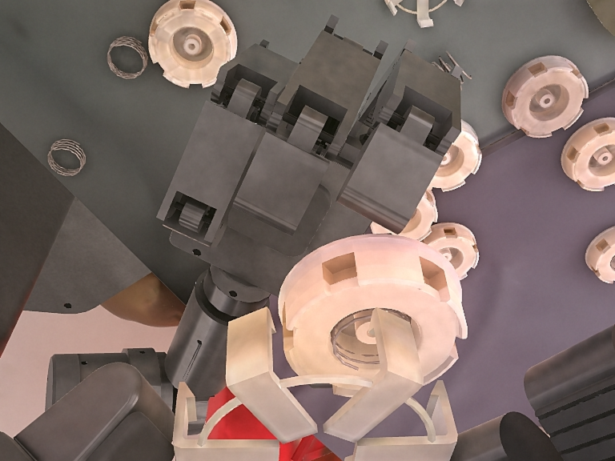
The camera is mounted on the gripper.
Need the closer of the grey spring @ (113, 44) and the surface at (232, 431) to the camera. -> The grey spring @ (113, 44)
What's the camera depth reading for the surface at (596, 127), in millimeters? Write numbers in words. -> Four hundred ninety-nine millimetres
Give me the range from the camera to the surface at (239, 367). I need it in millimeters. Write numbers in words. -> One hundred eleven millimetres
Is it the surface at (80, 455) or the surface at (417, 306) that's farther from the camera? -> The surface at (417, 306)
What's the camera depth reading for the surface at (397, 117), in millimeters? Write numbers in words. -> One hundred ninety-one millimetres
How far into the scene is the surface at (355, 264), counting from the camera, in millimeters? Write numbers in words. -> One hundred eighty-two millimetres
